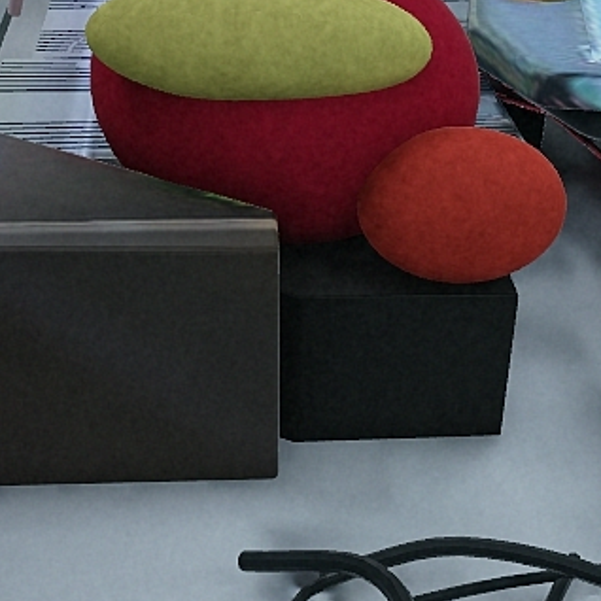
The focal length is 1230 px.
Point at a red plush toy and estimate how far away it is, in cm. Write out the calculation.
Pixel: (216, 97)
Edges: (87, 39), (534, 148)
Span in the image = √((534 - 87)² + (148 - 39)²) = 460 px
Physical span ≈ 15.9 cm
Depth = focal length · physical span / span in the image = 1230 · 15.9 / 460 = 42.5 cm
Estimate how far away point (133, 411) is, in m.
0.44
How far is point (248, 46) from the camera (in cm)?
40.9
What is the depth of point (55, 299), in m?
0.41
